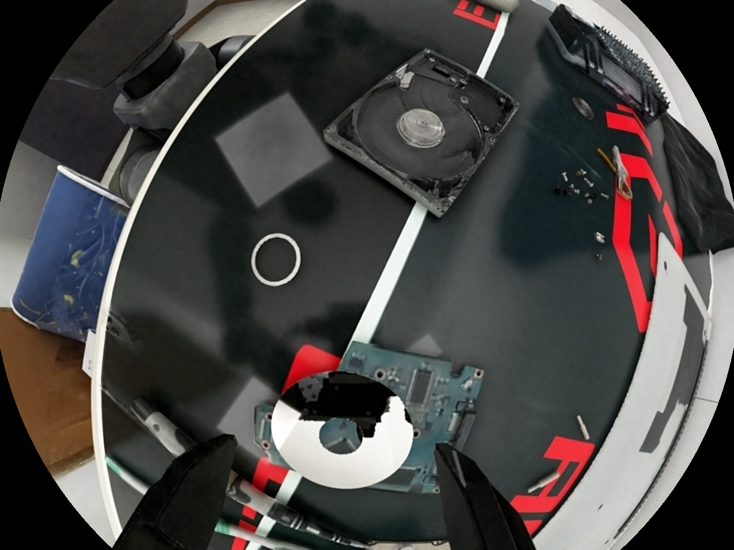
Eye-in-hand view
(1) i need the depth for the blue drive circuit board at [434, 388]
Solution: 4.0 in.
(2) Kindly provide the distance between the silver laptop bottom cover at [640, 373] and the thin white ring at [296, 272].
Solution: 9.6 in.
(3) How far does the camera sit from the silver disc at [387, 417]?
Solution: 3.9 in.
